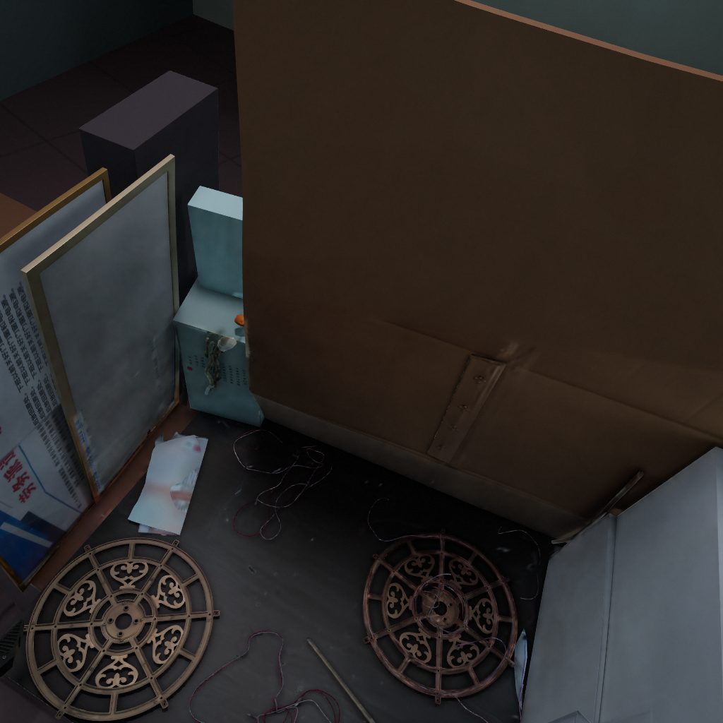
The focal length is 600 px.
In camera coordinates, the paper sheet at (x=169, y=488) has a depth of 42 in.
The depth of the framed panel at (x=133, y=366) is 36 in.
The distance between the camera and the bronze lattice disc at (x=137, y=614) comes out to 36 in.
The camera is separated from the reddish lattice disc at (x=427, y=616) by 39 in.
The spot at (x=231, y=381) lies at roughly 42 in from the camera.
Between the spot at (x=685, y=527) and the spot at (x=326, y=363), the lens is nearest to the spot at (x=685, y=527).
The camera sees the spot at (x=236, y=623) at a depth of 37 in.
